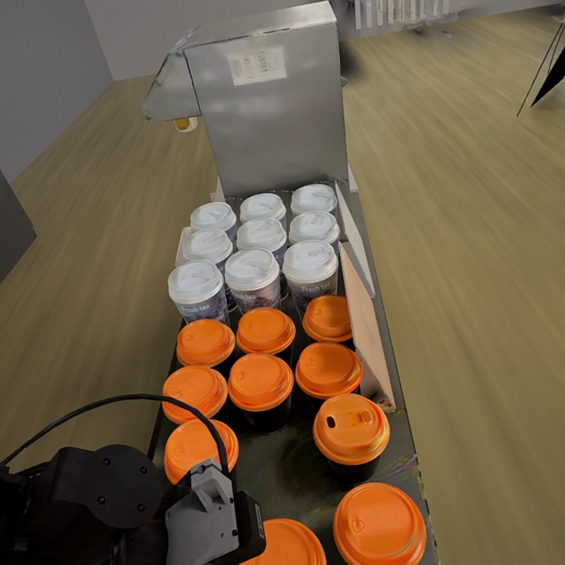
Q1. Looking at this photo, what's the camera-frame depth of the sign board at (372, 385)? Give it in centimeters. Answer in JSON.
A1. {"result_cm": 67.2}

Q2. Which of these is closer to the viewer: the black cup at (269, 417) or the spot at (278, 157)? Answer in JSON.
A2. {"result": "black cup at (269, 417)"}

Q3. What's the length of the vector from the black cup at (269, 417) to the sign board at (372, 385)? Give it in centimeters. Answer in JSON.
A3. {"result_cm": 16.7}

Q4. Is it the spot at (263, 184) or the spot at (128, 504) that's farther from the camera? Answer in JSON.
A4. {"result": "spot at (263, 184)"}

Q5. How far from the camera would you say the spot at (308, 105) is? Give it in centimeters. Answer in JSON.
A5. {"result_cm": 80.1}

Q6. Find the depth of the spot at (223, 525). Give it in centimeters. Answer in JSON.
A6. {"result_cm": 33.8}

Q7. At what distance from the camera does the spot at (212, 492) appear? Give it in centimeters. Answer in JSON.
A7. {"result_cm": 35.3}

